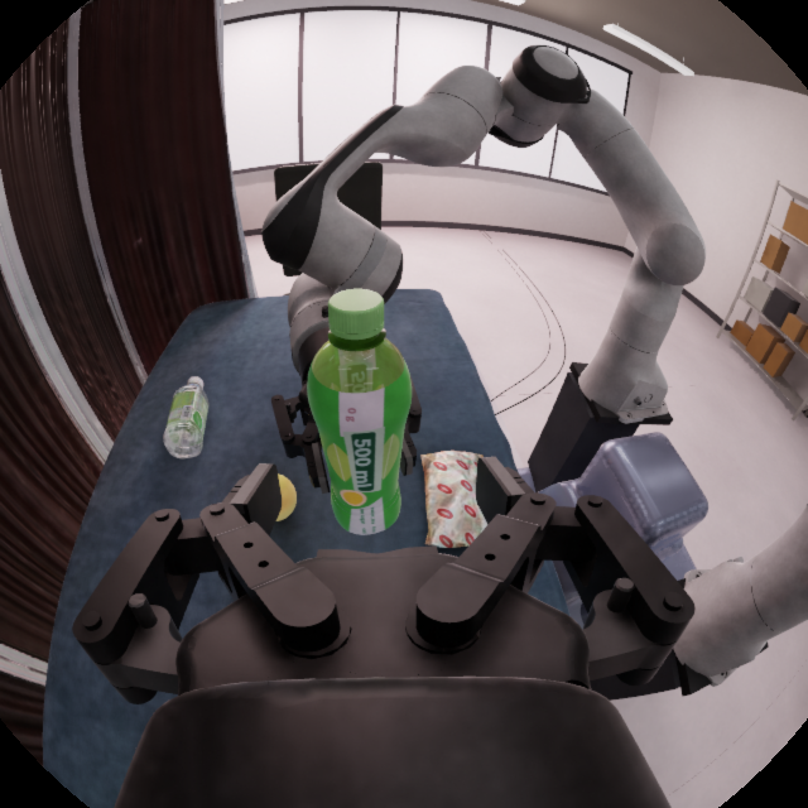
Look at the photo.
Relative to the jaws and in their own frame, the point at (301, 246) is 8.0 centimetres to the left, 14.7 centimetres up and 23.3 centimetres forward.
Relative to the jaws and in their own frame, the point at (417, 155) is 5.1 centimetres to the right, 29.0 centimetres up and 30.6 centimetres forward.
Relative to the jaws and in their own frame, the point at (742, 575) is 40.2 centimetres to the right, 17.9 centimetres down and 1.3 centimetres forward.
The gap from the gripper tips to the green drink bottle at (365, 474) is around 8.7 centimetres.
